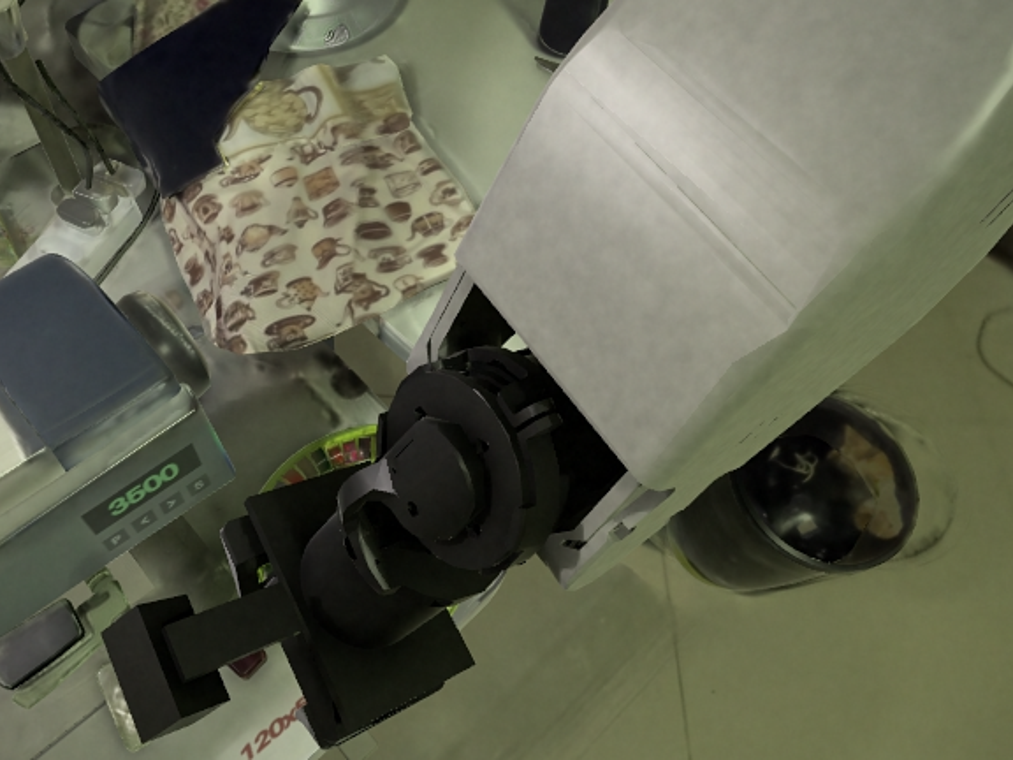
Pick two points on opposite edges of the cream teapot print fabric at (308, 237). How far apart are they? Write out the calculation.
Real size ≈ 21.9 cm
Endpoints: (190, 290), (451, 174)
Apparent size = √((451 − 190)² + (290 − 174)²) = 286 px
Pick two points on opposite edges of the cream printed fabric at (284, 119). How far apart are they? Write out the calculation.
Real size ≈ 15.9 cm
Endpoints: (214, 139), (402, 86)
Apparent size = √((402 − 214)² + (139 − 86)²) = 195 px
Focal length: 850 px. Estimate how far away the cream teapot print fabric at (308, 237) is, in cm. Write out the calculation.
Depth = focal length × real size / apparent size = 850 × 21.9 / 286 = 65.1 cm
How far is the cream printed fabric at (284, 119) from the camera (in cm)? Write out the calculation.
Depth = focal length × real size / apparent size = 850 × 15.9 / 195 = 69.3 cm
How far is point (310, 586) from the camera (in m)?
0.34
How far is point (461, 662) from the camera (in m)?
0.36
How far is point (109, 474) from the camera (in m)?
0.39
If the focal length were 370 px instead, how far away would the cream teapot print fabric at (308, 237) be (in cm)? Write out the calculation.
Depth = focal length × real size / apparent size = 370 × 21.9 / 286 = 28.3 cm
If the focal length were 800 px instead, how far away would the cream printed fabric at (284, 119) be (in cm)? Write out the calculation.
Depth = focal length × real size / apparent size = 800 × 15.9 / 195 = 65.2 cm
